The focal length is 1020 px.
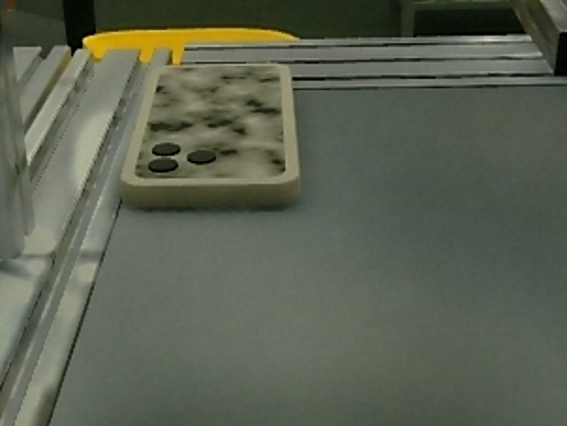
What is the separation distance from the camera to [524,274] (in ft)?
1.226

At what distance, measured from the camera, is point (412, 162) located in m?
0.466

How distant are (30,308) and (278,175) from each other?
12.4 centimetres

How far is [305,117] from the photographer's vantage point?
1.699ft

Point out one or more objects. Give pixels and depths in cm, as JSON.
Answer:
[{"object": "telephone", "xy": [188, 126], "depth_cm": 47.4}]

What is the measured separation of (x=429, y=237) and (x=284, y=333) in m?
0.088

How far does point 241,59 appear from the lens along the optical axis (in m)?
0.601

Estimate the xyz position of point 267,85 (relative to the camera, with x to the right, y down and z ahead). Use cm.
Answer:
(-0.8, -6.5, 52.4)

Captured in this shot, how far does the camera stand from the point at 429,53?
1.984 ft

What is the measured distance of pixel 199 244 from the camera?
39.5 centimetres

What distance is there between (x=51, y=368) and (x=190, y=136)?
0.565ft

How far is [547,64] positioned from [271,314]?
30.1cm

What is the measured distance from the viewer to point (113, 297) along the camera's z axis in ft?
1.178

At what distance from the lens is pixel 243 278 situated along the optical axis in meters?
0.371

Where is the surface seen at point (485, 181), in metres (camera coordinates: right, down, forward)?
(0.086, -0.014, 0.447)
